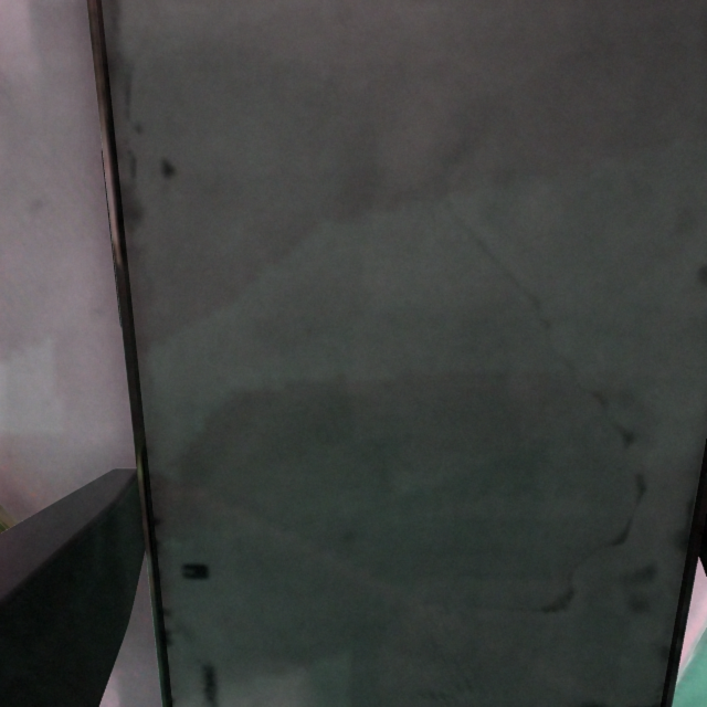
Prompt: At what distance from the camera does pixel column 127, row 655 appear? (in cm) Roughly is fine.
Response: 15 cm.

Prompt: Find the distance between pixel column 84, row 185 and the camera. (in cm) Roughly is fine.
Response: 12 cm.

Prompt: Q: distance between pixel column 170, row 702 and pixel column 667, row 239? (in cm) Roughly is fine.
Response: 10 cm.

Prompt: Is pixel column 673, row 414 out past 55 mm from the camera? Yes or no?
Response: Yes.

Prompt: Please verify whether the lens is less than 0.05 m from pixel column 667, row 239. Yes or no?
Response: No.

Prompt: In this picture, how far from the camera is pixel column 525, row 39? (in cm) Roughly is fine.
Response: 9 cm.

